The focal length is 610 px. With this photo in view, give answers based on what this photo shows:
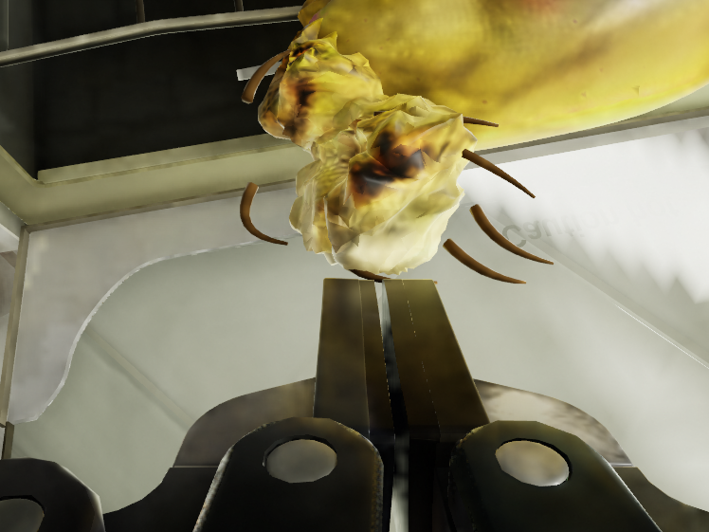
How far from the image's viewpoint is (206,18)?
0.387 feet

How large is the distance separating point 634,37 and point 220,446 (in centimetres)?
8.9

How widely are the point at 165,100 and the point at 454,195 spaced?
98 mm

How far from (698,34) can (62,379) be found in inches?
5.41

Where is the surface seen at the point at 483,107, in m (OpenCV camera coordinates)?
(0.020, -0.025, 0.097)

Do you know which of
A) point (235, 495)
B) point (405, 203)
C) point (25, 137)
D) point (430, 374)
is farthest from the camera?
point (25, 137)

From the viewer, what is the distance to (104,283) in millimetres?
144

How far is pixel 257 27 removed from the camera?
0.165 m

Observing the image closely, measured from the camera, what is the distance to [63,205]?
5.91 inches

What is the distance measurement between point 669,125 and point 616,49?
0.081 metres

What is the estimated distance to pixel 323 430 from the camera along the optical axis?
47mm

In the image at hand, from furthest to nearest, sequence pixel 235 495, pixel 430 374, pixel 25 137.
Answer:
pixel 25 137 > pixel 430 374 > pixel 235 495

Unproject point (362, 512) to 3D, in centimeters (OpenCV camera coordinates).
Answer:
(0.0, 1.6, 3.9)

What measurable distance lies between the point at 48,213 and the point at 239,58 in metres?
0.063

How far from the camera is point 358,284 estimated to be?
0.082m

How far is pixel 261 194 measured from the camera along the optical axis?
0.517 feet

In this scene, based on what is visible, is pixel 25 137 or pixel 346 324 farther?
pixel 25 137

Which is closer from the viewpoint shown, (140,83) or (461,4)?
(461,4)

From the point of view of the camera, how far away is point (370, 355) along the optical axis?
6.4 centimetres

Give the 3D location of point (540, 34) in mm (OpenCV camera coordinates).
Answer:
(29, -36, 95)

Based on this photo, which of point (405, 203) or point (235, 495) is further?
point (405, 203)

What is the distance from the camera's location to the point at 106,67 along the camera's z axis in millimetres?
159

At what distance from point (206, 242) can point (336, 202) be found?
0.248ft
